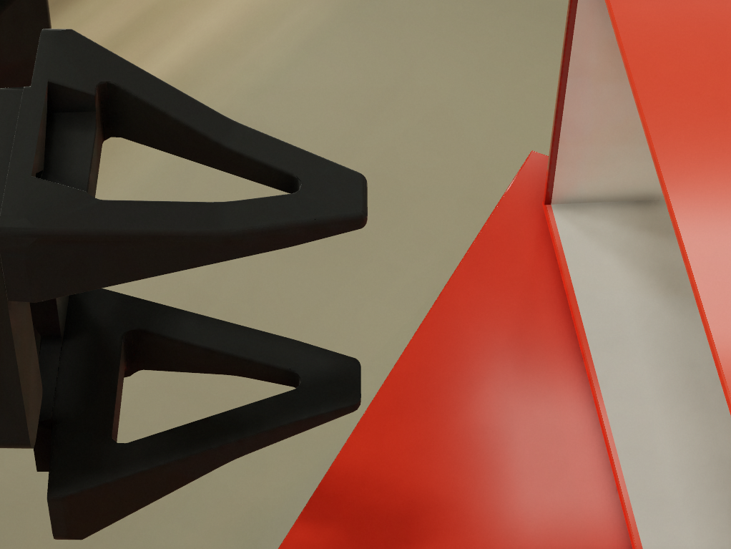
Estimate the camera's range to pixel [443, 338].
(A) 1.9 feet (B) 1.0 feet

A

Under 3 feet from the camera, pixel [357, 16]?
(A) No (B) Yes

A

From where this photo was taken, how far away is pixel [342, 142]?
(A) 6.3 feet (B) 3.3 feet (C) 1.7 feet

A

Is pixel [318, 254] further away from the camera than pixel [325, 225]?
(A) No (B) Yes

B

